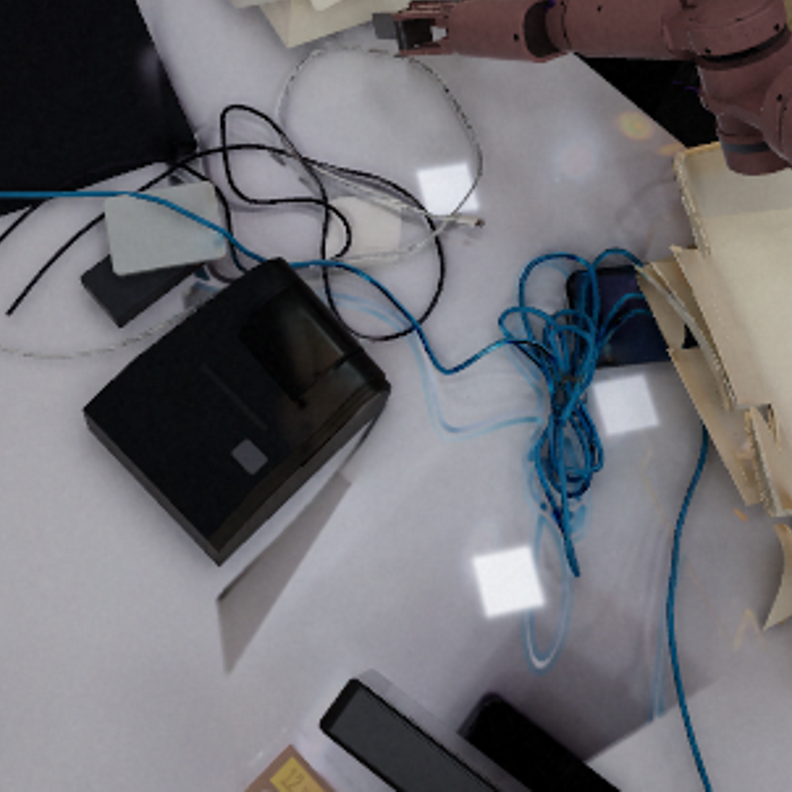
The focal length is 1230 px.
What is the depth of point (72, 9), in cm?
102.3
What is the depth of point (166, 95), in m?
0.997
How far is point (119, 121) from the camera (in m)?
0.986
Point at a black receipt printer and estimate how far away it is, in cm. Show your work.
Location: (242, 368)
Endpoints: (147, 491), (333, 314)
Size in pixels = sqrt((333 - 147)**2 + (491 - 314)**2) = 257 px
Actual size ~ 17.7 cm
Depth = focal length * actual size / size in pixels = 1230 * 17.7 / 257 = 84.7 cm
